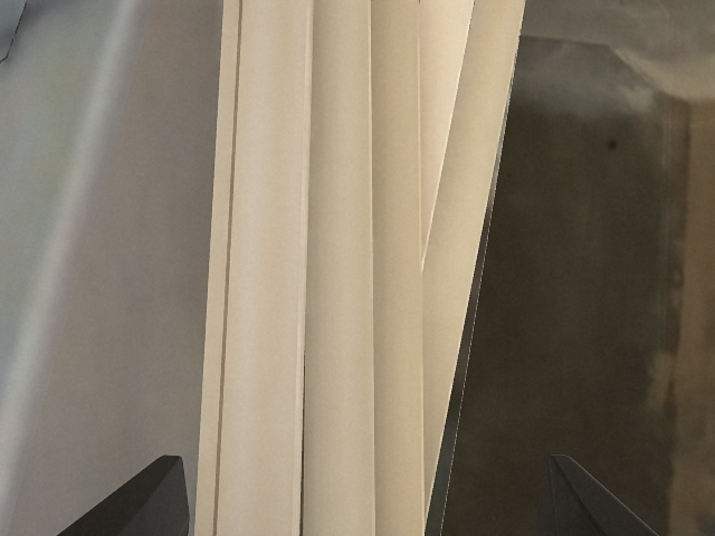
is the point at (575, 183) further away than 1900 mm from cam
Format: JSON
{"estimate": false}

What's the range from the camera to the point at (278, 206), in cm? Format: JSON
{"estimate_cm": 17.6}

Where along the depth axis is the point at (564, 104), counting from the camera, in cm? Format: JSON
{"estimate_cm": 118.6}

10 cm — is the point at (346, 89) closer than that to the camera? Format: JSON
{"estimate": false}

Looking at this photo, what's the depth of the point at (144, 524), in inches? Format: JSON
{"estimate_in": 3.6}

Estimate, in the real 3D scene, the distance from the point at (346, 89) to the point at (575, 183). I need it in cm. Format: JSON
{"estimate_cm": 102.6}

